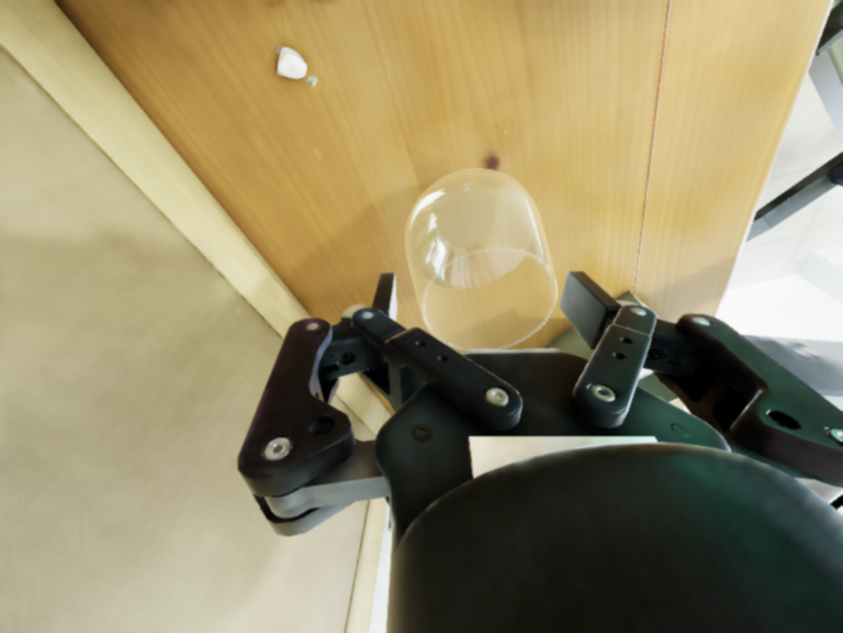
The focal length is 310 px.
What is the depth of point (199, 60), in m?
0.179
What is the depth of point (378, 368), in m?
0.121
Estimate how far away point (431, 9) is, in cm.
16.5
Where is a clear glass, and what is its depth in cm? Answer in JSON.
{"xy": [456, 279], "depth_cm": 24.7}
